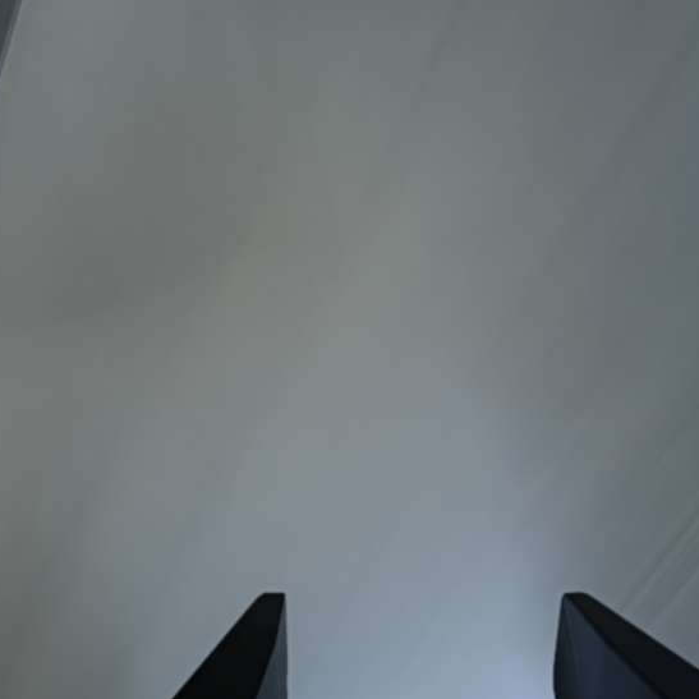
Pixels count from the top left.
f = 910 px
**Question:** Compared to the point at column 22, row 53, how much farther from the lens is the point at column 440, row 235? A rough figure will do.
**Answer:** approx. 5 cm

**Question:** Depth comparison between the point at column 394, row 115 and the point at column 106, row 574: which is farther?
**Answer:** the point at column 106, row 574

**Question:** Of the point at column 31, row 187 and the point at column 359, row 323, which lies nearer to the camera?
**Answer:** the point at column 31, row 187

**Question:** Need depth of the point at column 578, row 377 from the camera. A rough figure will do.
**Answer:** approx. 22 cm

